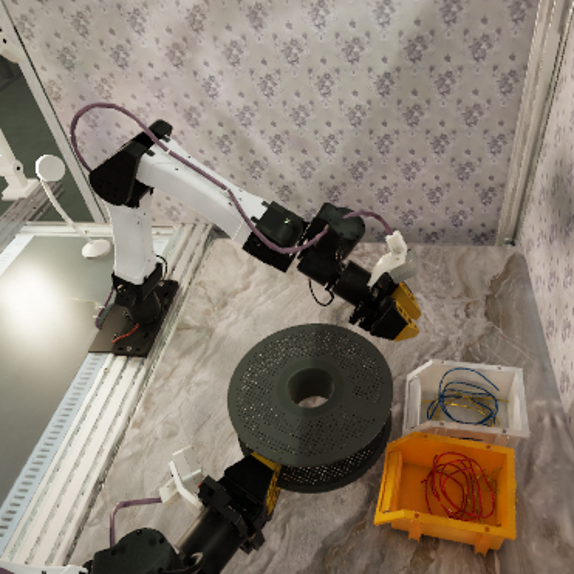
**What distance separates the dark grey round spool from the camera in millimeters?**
616 mm.

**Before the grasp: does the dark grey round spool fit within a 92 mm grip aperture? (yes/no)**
No.

